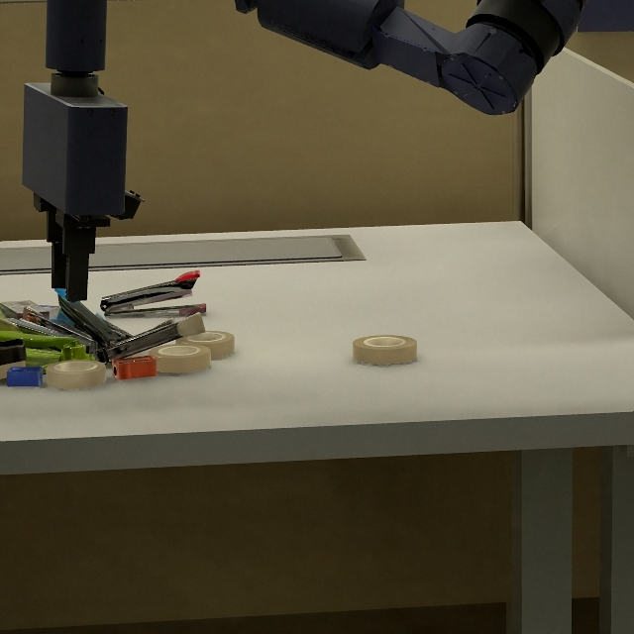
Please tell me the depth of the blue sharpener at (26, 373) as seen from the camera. Approx. 5.6 ft.
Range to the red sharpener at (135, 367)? Approx. 5.6 ft.
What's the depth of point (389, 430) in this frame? Approx. 5.2 ft.
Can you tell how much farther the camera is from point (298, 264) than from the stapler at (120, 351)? Approx. 1.3 ft.
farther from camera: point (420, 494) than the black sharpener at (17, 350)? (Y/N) Y.
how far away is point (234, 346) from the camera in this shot Approx. 5.9 ft.
